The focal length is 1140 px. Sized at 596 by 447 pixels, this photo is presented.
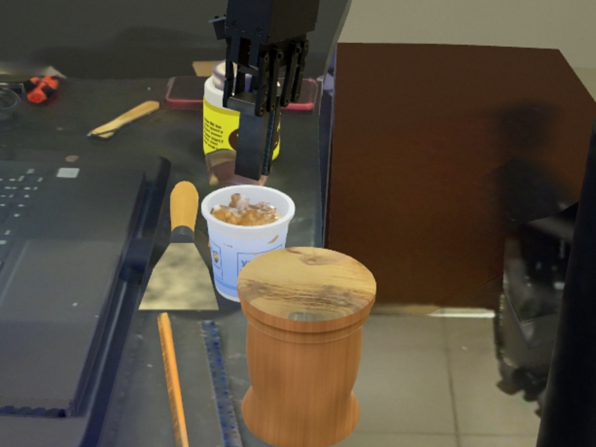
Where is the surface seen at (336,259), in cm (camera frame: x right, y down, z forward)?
(2.7, 2.5, 78.0)

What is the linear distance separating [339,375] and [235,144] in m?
0.427

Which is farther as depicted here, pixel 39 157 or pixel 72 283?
pixel 39 157

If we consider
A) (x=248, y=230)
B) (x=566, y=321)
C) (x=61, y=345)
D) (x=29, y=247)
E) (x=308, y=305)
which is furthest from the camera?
(x=566, y=321)

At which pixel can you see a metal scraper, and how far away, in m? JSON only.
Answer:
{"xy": [175, 292], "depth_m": 0.933}

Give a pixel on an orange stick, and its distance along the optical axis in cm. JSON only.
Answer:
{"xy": [178, 420], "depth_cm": 78.2}

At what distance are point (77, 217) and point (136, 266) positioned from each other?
0.081 metres

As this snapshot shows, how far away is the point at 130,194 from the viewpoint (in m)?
1.035

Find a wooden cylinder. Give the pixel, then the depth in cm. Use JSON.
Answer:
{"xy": [308, 377], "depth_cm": 74.5}

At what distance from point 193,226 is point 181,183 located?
0.061 meters

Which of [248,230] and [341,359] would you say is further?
[248,230]

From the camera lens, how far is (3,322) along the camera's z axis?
33.45 inches

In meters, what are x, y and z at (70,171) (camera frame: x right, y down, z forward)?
(-0.213, -0.049, 1.068)

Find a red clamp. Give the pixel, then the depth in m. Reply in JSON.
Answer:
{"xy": [46, 86], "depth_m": 1.275}

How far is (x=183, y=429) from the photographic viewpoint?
77.3 cm

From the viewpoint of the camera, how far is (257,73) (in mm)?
944

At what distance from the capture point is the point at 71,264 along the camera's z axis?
3.033 ft

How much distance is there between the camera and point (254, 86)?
99.0cm

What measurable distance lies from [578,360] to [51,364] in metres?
0.506

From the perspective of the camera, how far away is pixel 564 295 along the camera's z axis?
1.080 m

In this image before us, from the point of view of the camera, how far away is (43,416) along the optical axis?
0.778 meters
